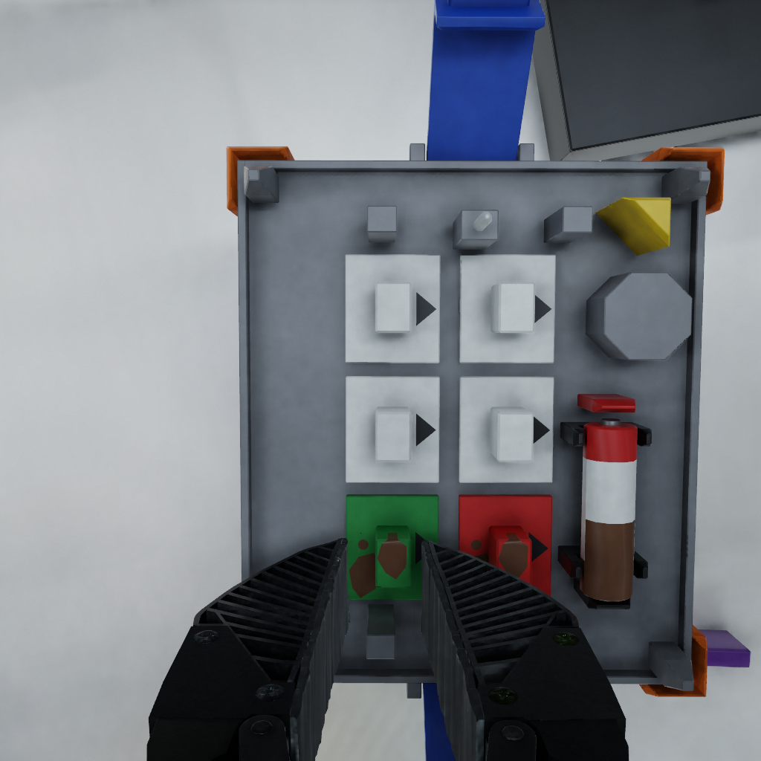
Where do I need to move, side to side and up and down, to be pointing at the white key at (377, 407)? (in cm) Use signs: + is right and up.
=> (-0.2, 4.4)
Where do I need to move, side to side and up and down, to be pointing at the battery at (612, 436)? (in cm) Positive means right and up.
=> (6.2, 4.0)
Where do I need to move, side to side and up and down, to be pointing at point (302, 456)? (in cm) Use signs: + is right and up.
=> (-2.5, 2.8)
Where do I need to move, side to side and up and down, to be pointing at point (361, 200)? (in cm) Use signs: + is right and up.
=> (-0.7, 10.5)
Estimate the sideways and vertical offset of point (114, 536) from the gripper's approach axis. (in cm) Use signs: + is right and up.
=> (-13.1, -4.8)
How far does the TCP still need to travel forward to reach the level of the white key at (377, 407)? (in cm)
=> 2.3
